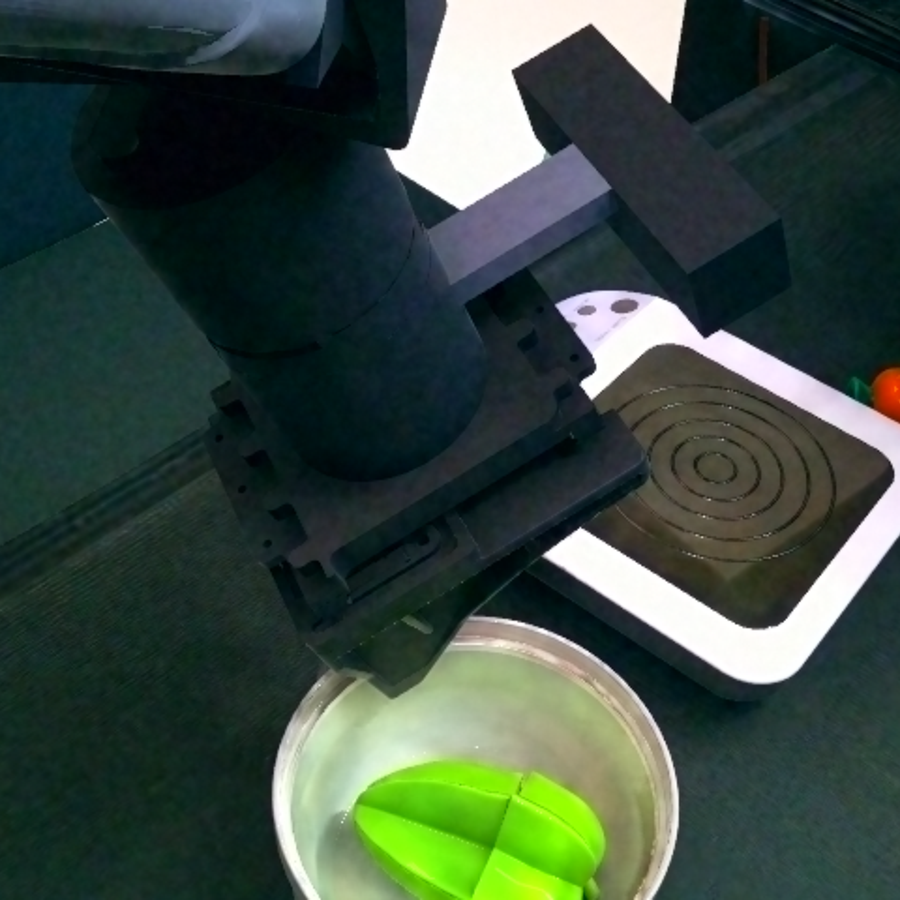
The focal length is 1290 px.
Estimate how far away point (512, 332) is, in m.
0.34
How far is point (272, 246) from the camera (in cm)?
25.2
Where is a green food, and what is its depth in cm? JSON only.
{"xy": [422, 837], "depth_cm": 38.0}
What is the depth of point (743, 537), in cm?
47.3
